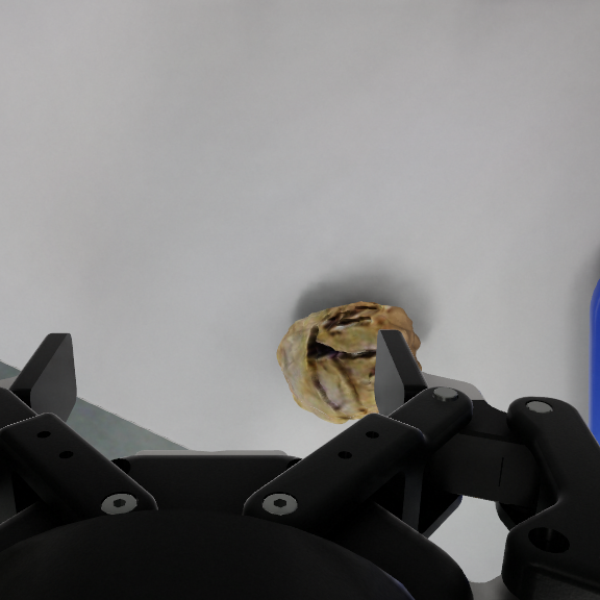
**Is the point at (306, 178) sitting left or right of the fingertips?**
Right

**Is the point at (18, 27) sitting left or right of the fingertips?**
Left

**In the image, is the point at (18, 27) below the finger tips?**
No

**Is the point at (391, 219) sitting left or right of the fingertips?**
Right

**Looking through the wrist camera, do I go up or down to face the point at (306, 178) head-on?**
Up

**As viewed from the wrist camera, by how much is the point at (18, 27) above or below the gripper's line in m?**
Up by 0.092 m

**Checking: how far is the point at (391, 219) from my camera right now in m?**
Around 0.362 m

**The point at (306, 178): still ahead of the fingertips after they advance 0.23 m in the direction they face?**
No

